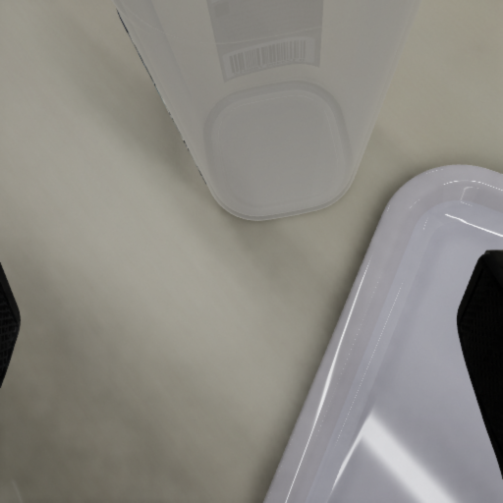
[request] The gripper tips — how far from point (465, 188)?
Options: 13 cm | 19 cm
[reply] 13 cm
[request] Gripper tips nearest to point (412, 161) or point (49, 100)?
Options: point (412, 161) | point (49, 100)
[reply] point (412, 161)
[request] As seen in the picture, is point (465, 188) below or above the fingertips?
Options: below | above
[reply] above
